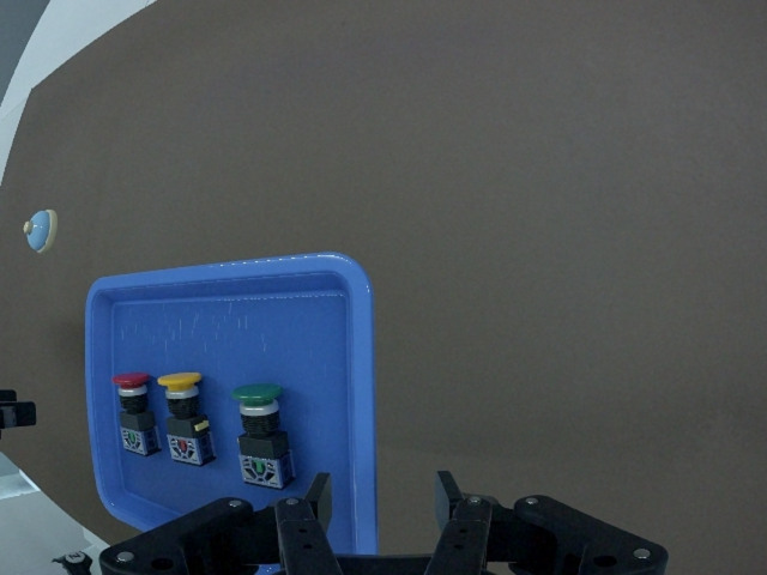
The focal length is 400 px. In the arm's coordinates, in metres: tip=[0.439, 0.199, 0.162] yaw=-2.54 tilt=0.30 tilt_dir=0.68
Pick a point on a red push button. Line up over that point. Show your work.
Red push button: pixel (138, 421)
Going straight down, the gripper lands at: (427, 436)
Offset right in the picture: about -0.259 m
Offset up in the picture: about -0.015 m (as if seen from straight overhead; perspective puts the point's pixel above the landing spot)
Picture right, in the arm's axes = (cos(yaw), sin(yaw)) = (cos(-2.54), sin(-2.54)) = (-0.824, -0.566)
Picture up, in the arm's axes = (-sin(yaw), cos(yaw)) = (0.566, -0.824)
Move = offset right * picture right + offset up * picture up = -0.259 * (-0.824, -0.566) + (-0.015) * (0.566, -0.824) = (0.205, 0.159) m
New position = tip + move = (0.439, 0.199) + (0.205, 0.159) = (0.644, 0.358) m
Distance to move = sqrt(0.205^2 + 0.159^2) = 0.259 m
Lined up already (within 0.02 m)? 0.259 >= 0.02, so no
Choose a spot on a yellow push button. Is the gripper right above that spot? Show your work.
Yellow push button: pixel (187, 447)
Going straight down, the gripper lands at: (427, 436)
Offset right in the picture: about -0.197 m
Offset up in the picture: about -0.029 m
Picture right, in the arm's axes = (cos(yaw), sin(yaw)) = (cos(-2.54), sin(-2.54)) = (-0.824, -0.566)
Picture up, in the arm's axes = (-sin(yaw), cos(yaw)) = (0.566, -0.824)
Move = offset right * picture right + offset up * picture up = -0.197 * (-0.824, -0.566) + (-0.029) * (0.566, -0.824) = (0.146, 0.135) m
New position = tip + move = (0.439, 0.199) + (0.146, 0.135) = (0.585, 0.334) m
Distance to move = sqrt(0.146^2 + 0.135^2) = 0.199 m
Lined up (within 0.02 m)? 0.199 >= 0.02, so no
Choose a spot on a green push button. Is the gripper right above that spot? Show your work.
Green push button: pixel (263, 443)
Going straight down, the gripper lands at: (427, 436)
Offset right in the picture: about -0.113 m
Offset up in the picture: about -0.009 m
Picture right, in the arm's axes = (cos(yaw), sin(yaw)) = (cos(-2.54), sin(-2.54)) = (-0.824, -0.566)
Picture up, in the arm's axes = (-sin(yaw), cos(yaw)) = (0.566, -0.824)
Move = offset right * picture right + offset up * picture up = -0.113 * (-0.824, -0.566) + (-0.009) * (0.566, -0.824) = (0.088, 0.071) m
New position = tip + move = (0.439, 0.199) + (0.088, 0.071) = (0.527, 0.270) m
Distance to move = sqrt(0.088^2 + 0.071^2) = 0.113 m
Lined up (within 0.02 m)? 0.113 >= 0.02, so no
